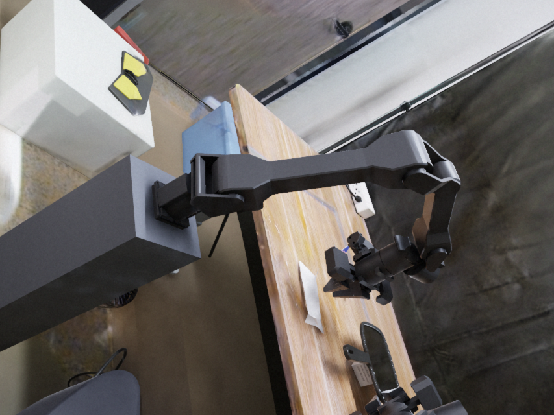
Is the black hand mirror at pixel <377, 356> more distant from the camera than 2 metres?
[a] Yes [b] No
b

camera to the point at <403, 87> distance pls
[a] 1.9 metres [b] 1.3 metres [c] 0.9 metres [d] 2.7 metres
d

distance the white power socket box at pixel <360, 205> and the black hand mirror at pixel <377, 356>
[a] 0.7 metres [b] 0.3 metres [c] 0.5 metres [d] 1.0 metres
a

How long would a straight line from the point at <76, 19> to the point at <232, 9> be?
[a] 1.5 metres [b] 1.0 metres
b

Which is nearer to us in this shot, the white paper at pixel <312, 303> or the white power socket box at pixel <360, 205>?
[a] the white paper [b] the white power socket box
a

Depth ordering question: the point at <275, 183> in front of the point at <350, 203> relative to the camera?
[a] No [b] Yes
b

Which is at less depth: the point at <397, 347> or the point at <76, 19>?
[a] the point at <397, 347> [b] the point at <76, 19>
a

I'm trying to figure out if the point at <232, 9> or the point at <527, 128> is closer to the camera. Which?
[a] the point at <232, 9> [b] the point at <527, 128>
b

